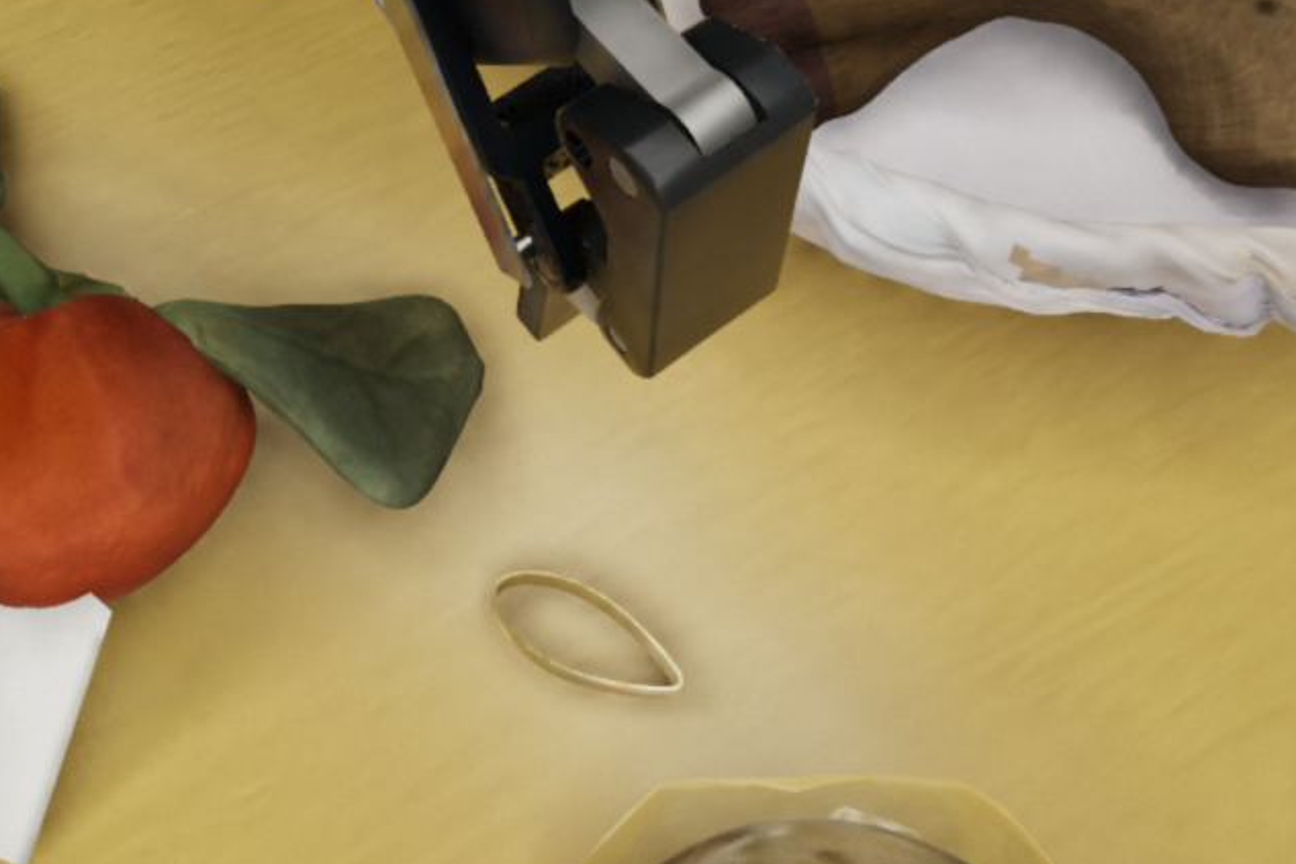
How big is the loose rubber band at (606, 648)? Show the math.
True size ≈ 5.4 cm
Endpoints: (492, 591), (682, 686)
Size in pixels = √((682 - 492)² + (686 - 591)²) = 212 px
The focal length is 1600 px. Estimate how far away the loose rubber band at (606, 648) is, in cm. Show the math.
Depth = focal length · true size / size in pixels = 1600 · 5.4 / 212 = 40.8 cm
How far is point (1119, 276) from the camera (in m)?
0.383
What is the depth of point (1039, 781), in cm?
41.1
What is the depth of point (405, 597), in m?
0.408
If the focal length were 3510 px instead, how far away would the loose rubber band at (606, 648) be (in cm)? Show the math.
Depth = focal length · true size / size in pixels = 3510 · 5.4 / 212 = 89.4 cm
